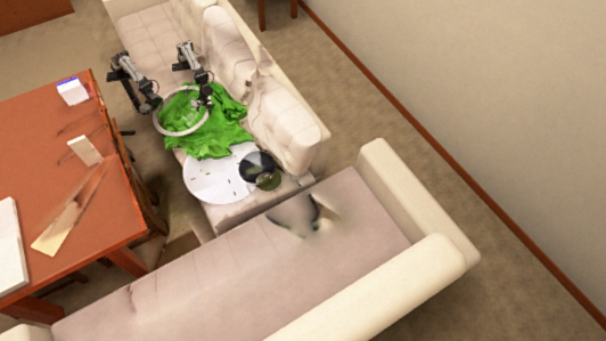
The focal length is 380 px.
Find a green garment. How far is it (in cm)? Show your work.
Location: (206, 141)
Endpoints: (192, 156), (238, 102)
Size in the image = sqrt((238 - 192)^2 + (156 - 102)^2) = 71 px
True size: about 46.3 cm
Distance = focal length * true size / size in the image = 380 * 46.3 / 71 = 247.8 cm
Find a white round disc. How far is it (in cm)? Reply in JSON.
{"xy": [207, 192], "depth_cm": 216.9}
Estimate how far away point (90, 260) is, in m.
1.80
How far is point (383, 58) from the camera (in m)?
2.94
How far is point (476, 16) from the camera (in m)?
2.02
